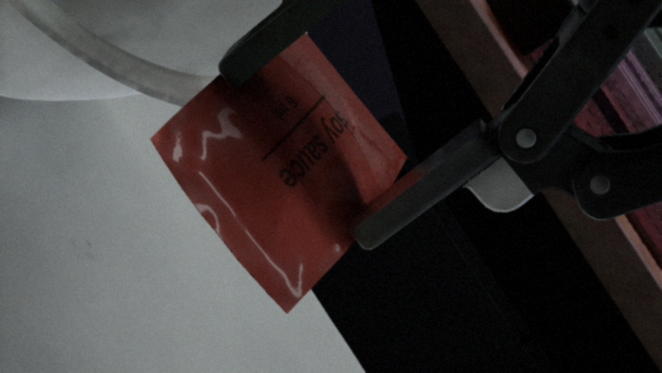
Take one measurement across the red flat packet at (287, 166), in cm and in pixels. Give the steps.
Actual span ~ 4.9 cm
Opposite edges: (215, 77), (351, 244)
Apparent span = sqrt((351 - 215)**2 + (244 - 77)**2) = 215 px
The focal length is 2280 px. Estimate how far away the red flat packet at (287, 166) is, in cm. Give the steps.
Depth = focal length * actual span / apparent span = 2280 * 4.9 / 215 = 52.0 cm
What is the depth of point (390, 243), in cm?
207.2
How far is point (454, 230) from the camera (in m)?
2.436
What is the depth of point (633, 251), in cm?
117.7
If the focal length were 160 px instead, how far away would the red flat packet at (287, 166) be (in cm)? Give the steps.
Depth = focal length * actual span / apparent span = 160 * 4.9 / 215 = 3.6 cm
